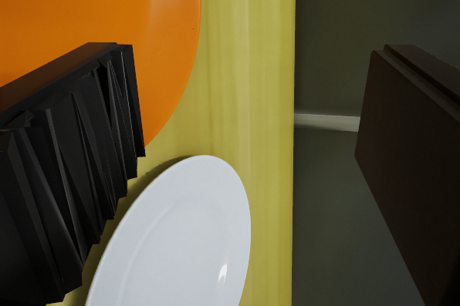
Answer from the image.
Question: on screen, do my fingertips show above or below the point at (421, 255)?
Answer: In the picture, the fingertips are above the point at (421, 255).

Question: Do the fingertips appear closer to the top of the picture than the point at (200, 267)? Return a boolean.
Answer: True.

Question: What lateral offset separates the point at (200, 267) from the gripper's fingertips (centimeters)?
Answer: 3.2 centimetres left, roughly.

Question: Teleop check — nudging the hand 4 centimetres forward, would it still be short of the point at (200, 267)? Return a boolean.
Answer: True

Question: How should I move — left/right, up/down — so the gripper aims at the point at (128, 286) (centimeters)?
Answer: Translate 5.7 centimetres left and 10.8 centimetres down.

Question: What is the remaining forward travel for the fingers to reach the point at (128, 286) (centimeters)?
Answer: Roughly 3.8 centimetres ahead of the tips.

